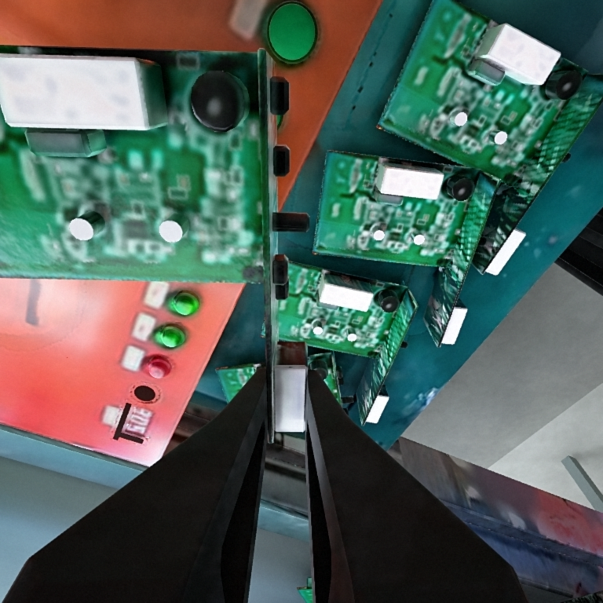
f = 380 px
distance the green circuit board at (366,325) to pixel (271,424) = 147 mm
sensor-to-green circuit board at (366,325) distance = 248 mm
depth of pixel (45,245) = 106 mm
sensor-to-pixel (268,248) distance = 85 mm
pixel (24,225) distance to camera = 103 mm
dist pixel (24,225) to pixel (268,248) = 72 mm
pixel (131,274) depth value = 111 mm
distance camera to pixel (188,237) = 105 mm
